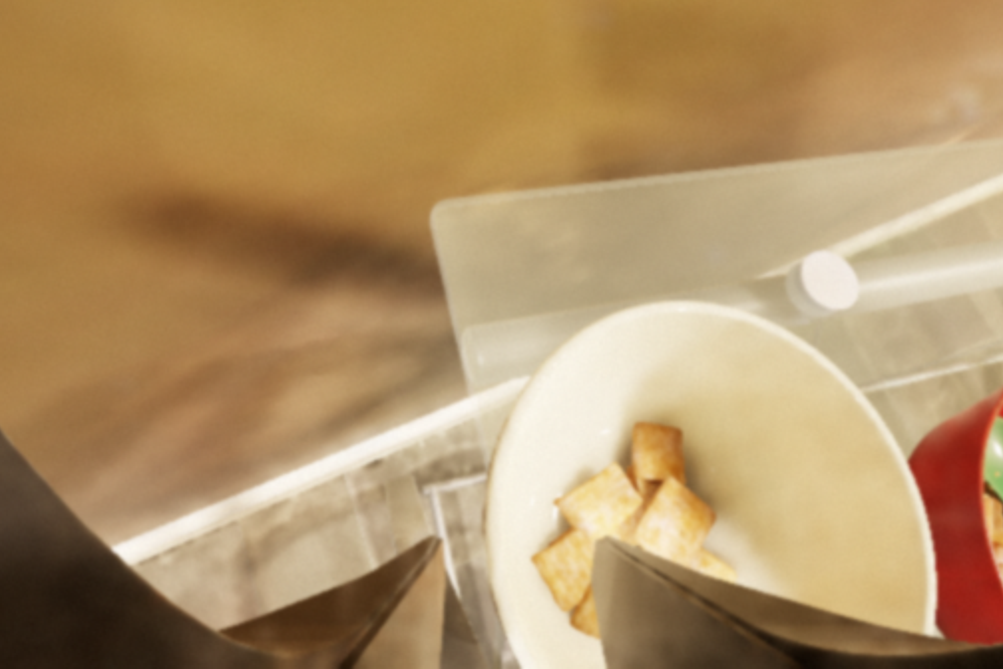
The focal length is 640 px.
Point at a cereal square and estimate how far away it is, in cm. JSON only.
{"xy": [683, 514], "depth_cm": 19.7}
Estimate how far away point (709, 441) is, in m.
0.21
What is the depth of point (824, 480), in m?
0.19
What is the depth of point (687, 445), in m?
0.21
